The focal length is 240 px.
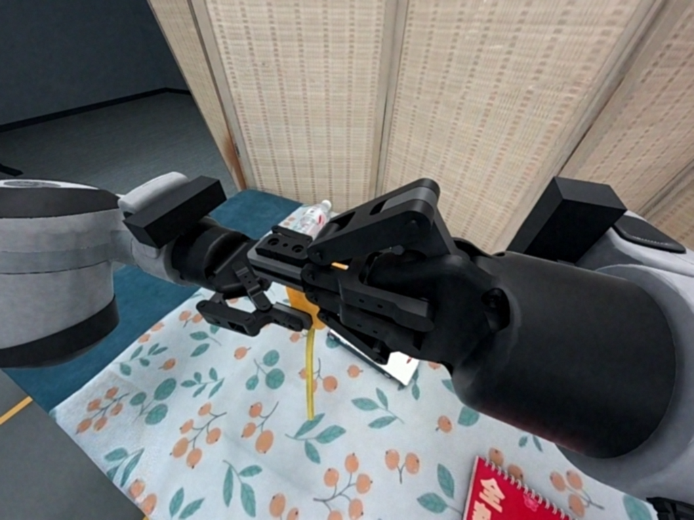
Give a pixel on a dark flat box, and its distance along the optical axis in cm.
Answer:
(330,335), 48.4 cm

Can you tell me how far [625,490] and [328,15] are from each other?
85.5 cm

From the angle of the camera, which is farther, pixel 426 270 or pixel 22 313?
pixel 22 313

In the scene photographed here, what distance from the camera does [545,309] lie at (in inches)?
3.22

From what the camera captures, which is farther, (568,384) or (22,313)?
(22,313)

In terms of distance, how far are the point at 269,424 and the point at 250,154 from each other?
0.802 meters

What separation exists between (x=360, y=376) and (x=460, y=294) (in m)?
0.401

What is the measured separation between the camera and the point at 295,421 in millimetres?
391

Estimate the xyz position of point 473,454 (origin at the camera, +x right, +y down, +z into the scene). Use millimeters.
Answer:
(192, 296, 364)

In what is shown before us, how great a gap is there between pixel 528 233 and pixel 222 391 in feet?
1.621

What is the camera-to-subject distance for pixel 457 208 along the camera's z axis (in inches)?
26.93

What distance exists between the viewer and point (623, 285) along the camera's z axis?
0.290 ft

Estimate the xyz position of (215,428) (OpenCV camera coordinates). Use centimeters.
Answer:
(-20.9, 26.9, 38.2)

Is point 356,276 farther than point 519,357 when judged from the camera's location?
Yes

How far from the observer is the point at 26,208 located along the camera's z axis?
0.640 feet

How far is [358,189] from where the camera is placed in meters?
0.920

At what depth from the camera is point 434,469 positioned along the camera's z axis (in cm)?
35.1

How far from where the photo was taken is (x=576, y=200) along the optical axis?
113 millimetres
